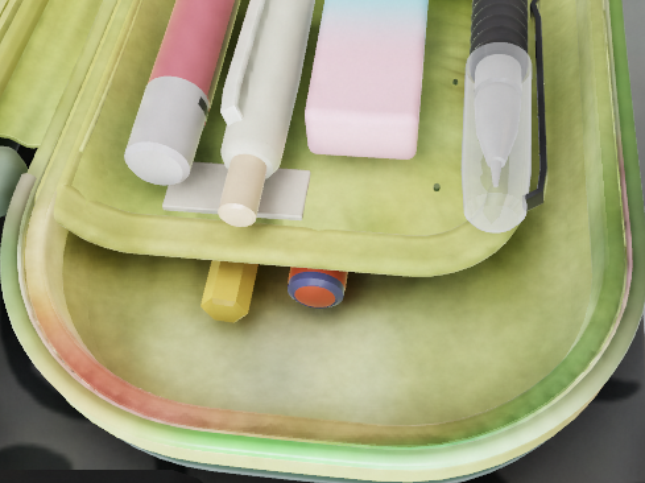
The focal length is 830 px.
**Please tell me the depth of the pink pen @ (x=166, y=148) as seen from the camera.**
Around 140mm.

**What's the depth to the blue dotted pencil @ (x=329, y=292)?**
The depth is 141mm.

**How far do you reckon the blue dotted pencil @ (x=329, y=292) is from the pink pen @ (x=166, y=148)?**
The distance is about 36mm.

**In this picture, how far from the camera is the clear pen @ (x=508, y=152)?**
About 135mm.

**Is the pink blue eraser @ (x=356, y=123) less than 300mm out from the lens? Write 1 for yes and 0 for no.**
1

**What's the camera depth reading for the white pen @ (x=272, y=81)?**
148mm, roughly.

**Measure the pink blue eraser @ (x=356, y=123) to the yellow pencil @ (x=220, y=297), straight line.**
Looks like 37mm.

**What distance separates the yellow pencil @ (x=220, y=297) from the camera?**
Approximately 141mm.

